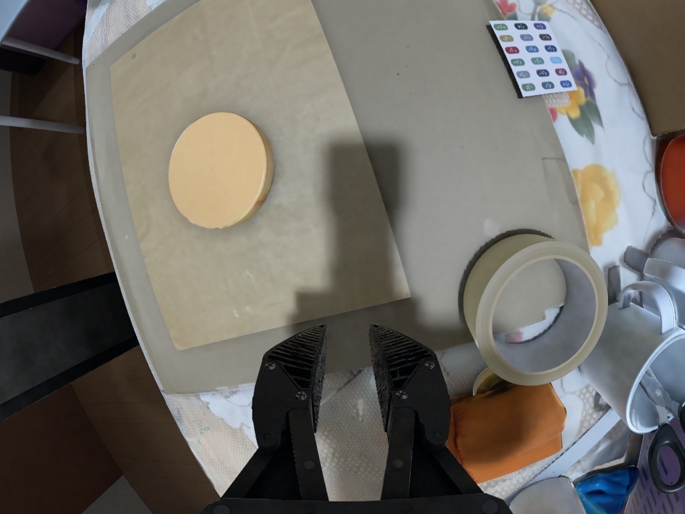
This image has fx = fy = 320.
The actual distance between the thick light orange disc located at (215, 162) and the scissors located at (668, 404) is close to 0.390 m.
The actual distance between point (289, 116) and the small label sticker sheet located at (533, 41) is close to 0.202 m.
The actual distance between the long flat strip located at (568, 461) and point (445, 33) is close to 0.408 m.
